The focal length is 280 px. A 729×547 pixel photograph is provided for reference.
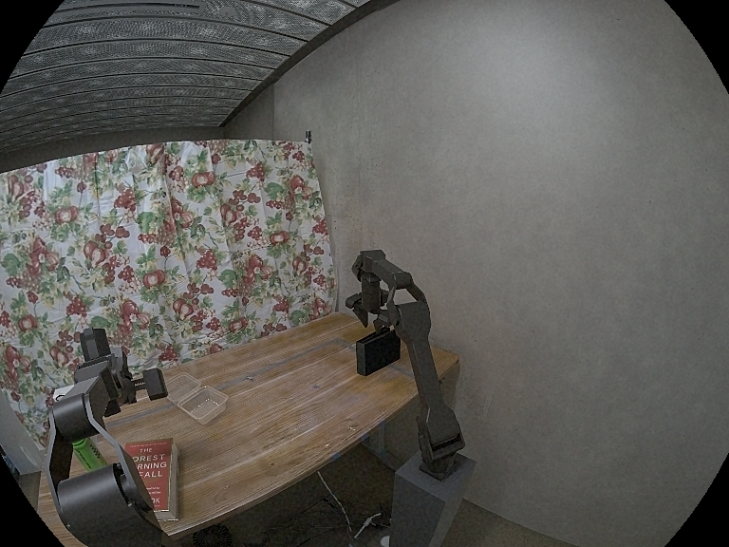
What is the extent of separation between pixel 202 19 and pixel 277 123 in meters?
0.976

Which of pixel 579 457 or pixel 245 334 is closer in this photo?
pixel 579 457

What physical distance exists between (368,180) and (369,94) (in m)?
0.413

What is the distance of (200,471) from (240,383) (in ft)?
1.307

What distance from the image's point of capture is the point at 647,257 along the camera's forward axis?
1.582ft

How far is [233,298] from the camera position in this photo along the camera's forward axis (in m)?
1.075

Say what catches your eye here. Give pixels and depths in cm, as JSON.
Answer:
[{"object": "clear clamshell container", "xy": [204, 402], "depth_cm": 73.2}, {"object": "black box", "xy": [388, 348], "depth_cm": 96.6}]

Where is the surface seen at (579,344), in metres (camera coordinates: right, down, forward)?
(0.666, 0.219, 0.669)

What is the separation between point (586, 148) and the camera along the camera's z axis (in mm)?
560

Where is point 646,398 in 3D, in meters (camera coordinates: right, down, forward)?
(0.877, 0.388, 0.484)

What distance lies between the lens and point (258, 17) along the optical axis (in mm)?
864

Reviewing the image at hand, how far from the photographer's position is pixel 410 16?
82.1 cm

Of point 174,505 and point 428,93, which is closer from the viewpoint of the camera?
point 174,505

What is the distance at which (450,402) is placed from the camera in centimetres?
108.1

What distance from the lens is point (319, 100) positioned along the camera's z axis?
134.5 centimetres

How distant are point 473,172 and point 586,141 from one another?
1.303 ft

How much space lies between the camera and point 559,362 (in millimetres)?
723

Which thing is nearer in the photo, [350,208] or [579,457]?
[579,457]
